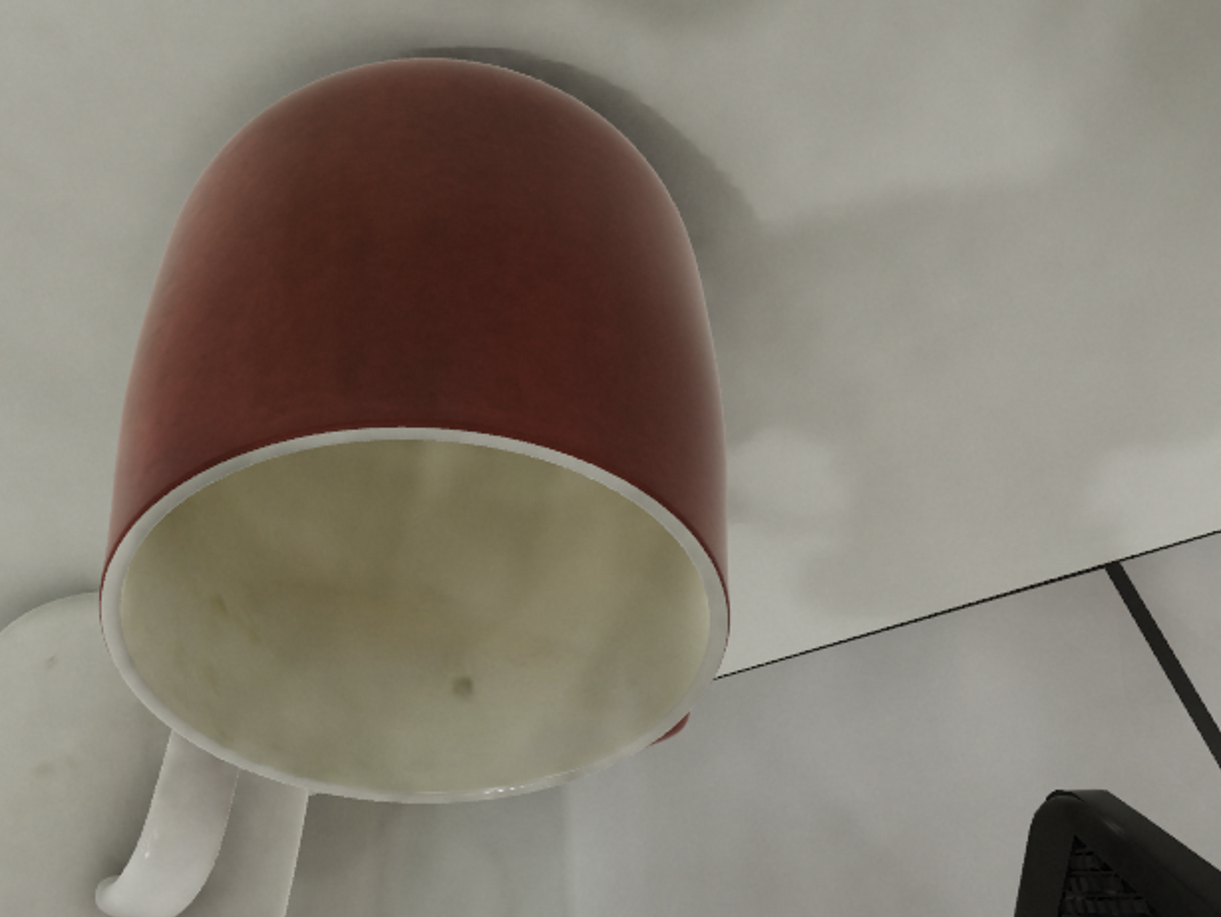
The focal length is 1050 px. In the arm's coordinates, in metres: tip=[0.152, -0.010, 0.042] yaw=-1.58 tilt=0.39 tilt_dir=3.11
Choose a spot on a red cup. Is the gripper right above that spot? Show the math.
Red cup: at (311, 438)
Spot straight below the gripper: (490, 230)
Offset right in the picture ~ -0.020 m
Offset up in the picture ~ 0.029 m (as if seen from straight overhead; perspective puts the point's pixel below the landing spot)
Picture right, in the arm's axes = (cos(yaw), sin(yaw)) = (cos(-1.58), sin(-1.58)) = (-0.009, -1.000)
Picture up, in the arm's axes = (-sin(yaw), cos(yaw)) = (1.000, -0.009)
Move = offset right * picture right + offset up * picture up = -0.020 * (-0.009, -1.000) + 0.029 * (1.000, -0.009) = (0.029, 0.020) m
New position = tip + move = (0.152, -0.010) + (0.029, 0.020) = (0.181, 0.010) m
Length of the move = sqrt(0.029**2 + 0.020**2) = 0.035 m
Lined up (within 0.02 m)? 0.035 >= 0.02, so no
